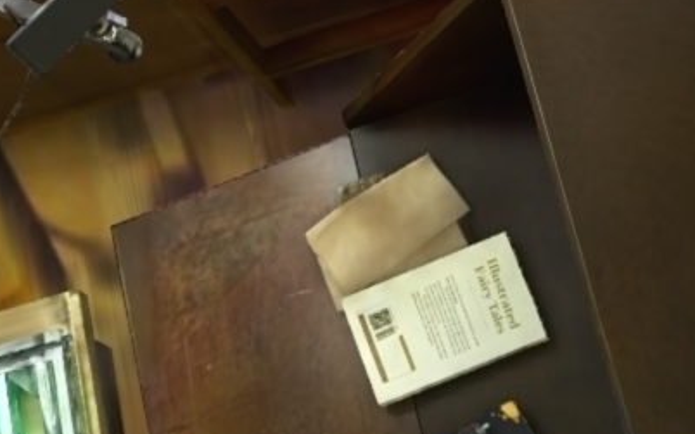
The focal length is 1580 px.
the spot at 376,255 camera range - 5.9 ft
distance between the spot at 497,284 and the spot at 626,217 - 0.9 ft
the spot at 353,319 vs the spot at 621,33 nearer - The spot at 621,33
